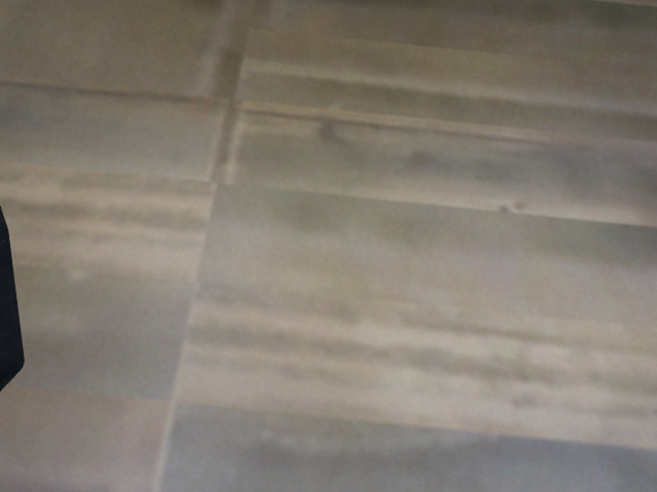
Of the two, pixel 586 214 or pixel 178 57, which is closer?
pixel 586 214

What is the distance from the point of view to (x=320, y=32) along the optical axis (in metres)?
0.804

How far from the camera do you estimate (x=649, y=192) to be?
707 millimetres

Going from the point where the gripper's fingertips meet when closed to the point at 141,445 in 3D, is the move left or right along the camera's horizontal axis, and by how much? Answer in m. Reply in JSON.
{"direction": "left", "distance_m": 0.172}

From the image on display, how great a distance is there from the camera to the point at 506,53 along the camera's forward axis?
0.803 m

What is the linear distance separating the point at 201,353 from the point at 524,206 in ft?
1.286

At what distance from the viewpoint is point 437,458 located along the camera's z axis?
0.554 m

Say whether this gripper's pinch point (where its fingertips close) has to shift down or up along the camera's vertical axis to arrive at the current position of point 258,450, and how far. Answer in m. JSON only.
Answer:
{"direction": "down", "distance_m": 0.180}

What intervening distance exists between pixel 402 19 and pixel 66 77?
445 mm

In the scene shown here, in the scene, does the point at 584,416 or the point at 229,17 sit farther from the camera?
the point at 229,17

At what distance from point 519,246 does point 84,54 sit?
0.584m

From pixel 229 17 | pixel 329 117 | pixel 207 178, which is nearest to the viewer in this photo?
pixel 207 178

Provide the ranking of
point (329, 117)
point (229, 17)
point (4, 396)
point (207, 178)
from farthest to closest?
point (229, 17) > point (329, 117) > point (207, 178) > point (4, 396)

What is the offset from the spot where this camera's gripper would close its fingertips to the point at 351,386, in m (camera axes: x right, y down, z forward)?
(0.020, 0.129, 0.501)

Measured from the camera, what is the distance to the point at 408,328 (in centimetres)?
61.2

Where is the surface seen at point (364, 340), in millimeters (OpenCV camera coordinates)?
(37, 95, 604)

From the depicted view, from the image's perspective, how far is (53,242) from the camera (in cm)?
63.8

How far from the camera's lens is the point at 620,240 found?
26.55 inches

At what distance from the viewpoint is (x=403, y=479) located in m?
0.544

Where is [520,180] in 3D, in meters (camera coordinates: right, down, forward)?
(0.226, -0.076, 0.706)

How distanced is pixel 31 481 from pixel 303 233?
347mm

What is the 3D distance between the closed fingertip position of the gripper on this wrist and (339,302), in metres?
0.545

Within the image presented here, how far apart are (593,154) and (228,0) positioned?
1.705 ft

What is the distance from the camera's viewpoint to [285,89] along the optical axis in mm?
754

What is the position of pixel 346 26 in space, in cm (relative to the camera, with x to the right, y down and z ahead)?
(2.4, -29.7, 81.2)

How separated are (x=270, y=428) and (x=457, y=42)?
55.7 cm
